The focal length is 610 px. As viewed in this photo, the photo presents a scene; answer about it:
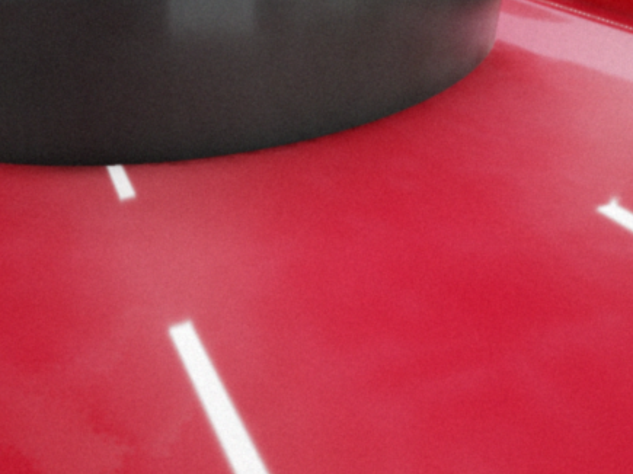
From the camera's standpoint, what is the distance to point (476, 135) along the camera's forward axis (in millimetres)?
108

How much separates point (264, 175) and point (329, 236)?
17mm

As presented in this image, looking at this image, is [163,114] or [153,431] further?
[163,114]

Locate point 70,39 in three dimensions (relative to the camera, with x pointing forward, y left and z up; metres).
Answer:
(0.080, 0.035, 0.028)

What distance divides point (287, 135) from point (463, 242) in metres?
0.03

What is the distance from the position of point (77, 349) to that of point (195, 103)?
0.04 meters

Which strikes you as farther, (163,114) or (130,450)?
(163,114)

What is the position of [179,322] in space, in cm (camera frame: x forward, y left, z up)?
(7.0, 1.6, -0.9)

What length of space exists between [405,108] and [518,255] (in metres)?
0.04

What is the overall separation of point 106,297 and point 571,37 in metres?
0.12

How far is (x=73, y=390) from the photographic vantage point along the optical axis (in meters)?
0.06

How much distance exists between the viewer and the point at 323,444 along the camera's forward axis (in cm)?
6.0

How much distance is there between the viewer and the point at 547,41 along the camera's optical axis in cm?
14.6

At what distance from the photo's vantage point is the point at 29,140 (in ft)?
0.29

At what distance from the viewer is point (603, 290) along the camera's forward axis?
80mm

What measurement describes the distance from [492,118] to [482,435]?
65mm

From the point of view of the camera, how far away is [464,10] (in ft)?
0.38

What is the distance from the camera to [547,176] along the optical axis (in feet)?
0.33

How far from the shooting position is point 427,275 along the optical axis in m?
0.08

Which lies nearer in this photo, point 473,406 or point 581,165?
point 473,406

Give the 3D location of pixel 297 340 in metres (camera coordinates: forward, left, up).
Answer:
(0.069, 0.003, -0.010)
